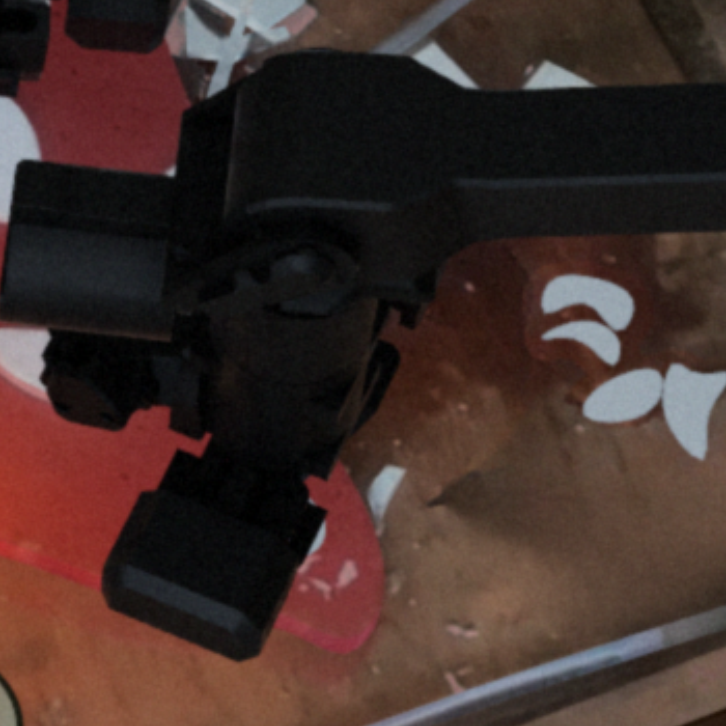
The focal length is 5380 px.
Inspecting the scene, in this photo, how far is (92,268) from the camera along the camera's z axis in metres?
1.829

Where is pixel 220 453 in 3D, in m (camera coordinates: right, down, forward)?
(-0.051, 0.032, 1.931)

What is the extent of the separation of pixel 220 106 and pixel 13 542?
0.844 ft

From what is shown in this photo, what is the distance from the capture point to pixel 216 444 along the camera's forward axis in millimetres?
1933

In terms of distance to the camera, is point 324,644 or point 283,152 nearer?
point 283,152

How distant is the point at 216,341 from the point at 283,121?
126 mm

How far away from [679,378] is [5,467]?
10.47 inches

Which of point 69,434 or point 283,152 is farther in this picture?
point 69,434

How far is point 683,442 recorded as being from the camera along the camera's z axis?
2.075m

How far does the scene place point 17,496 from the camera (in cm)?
203.0

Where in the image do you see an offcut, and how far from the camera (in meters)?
[687, 401], 2.084 meters

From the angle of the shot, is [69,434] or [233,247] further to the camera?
[69,434]

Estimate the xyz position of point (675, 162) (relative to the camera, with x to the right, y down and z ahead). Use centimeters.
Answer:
(10.2, -6.5, 175.3)

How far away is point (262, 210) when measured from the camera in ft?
5.794

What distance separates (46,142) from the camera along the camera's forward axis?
211.3 centimetres

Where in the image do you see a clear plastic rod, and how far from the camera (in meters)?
(654, 637), 2.026 meters

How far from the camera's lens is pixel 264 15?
216.0 cm

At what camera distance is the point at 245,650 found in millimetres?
1900

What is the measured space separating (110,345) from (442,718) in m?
0.207
